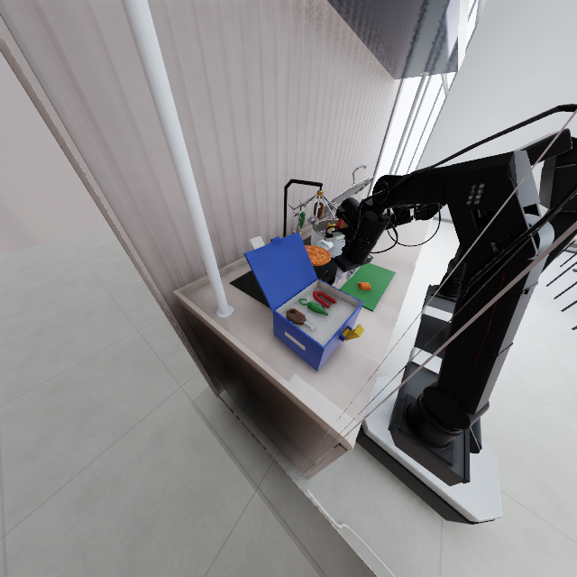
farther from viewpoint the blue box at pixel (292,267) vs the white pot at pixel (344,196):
the white pot
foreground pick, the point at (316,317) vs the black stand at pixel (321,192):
the point at (316,317)
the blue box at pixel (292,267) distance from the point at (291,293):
8 centimeters
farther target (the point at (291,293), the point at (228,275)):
the point at (228,275)
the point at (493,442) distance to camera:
110 centimeters
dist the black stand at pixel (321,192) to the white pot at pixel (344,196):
47 centimeters
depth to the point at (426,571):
75 centimeters
